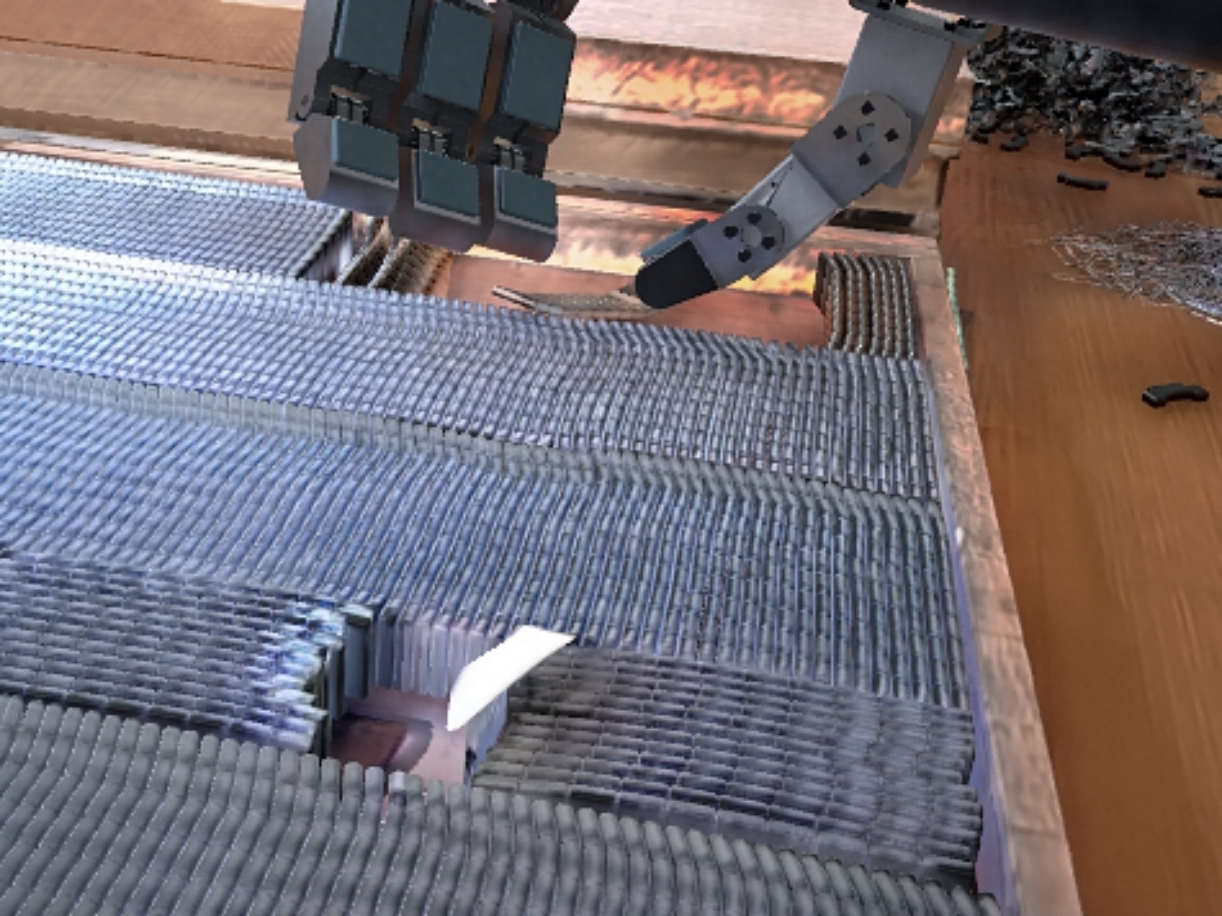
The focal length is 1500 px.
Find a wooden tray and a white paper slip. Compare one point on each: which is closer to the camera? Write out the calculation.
Wooden tray: pixel (225, 109), depth ≈ 57.1 cm
White paper slip: pixel (518, 659), depth ≈ 27.9 cm
Comparison: 27.9 < 57.1
Answer: white paper slip
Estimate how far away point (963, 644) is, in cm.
31.7
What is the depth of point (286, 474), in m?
0.36
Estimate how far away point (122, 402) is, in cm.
38.6
